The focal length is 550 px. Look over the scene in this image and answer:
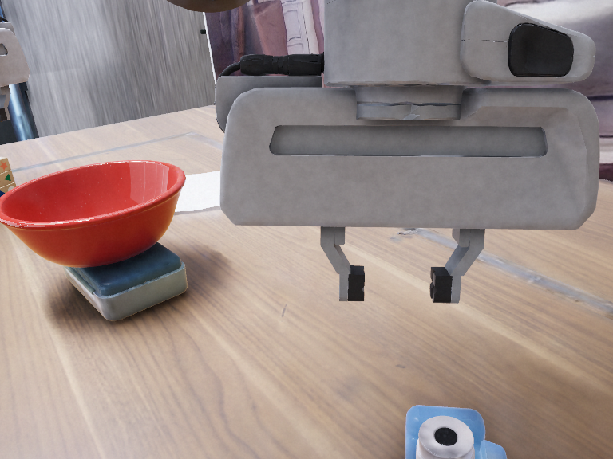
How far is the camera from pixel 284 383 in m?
0.382

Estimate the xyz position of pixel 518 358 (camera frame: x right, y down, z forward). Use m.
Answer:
(0.151, 0.092, 0.386)

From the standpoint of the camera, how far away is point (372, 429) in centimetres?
33.7

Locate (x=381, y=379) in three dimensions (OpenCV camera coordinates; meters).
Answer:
(0.052, 0.104, 0.377)

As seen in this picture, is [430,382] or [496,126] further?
[430,382]

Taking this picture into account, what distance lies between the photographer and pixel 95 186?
0.573m

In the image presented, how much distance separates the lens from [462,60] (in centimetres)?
25.1

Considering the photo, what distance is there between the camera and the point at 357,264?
53.1 centimetres

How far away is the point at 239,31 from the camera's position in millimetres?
1354

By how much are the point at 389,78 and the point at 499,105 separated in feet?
0.190

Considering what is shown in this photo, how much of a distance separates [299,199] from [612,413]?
23.4cm

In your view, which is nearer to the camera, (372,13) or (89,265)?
(372,13)

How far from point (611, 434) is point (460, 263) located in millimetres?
138

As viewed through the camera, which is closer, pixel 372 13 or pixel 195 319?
pixel 372 13

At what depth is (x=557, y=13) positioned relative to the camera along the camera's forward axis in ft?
2.109

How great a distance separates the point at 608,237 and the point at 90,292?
49.2 cm

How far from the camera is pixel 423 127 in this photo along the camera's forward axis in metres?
0.283
